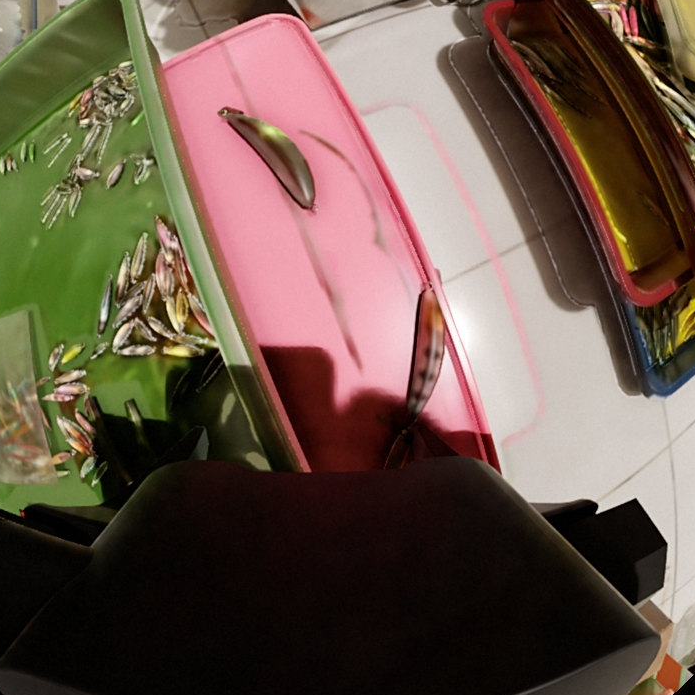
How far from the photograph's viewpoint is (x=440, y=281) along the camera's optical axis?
0.15 meters

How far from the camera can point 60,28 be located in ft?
0.34

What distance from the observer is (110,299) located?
15.6 centimetres

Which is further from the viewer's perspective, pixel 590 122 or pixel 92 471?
pixel 590 122

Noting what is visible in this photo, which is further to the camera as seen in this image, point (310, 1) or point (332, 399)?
point (310, 1)

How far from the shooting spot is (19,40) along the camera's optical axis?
21.3 centimetres

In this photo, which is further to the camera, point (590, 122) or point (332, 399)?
point (590, 122)

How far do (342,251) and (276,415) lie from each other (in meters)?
0.08

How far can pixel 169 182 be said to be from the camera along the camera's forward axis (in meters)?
0.10

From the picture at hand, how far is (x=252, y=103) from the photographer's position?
151 millimetres

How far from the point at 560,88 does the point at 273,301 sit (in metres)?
0.36

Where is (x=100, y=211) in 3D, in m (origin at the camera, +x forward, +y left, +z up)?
(0.153, 0.125, 0.065)

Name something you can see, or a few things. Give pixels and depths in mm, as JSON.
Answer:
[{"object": "large spotted lure", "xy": [418, 398], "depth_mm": 151}]

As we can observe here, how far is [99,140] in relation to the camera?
0.494 ft

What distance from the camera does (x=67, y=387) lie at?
0.511 ft

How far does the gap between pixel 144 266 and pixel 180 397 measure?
6.3cm

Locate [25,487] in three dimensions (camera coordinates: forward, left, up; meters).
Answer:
(0.169, 0.197, -0.101)

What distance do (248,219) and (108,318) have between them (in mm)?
84
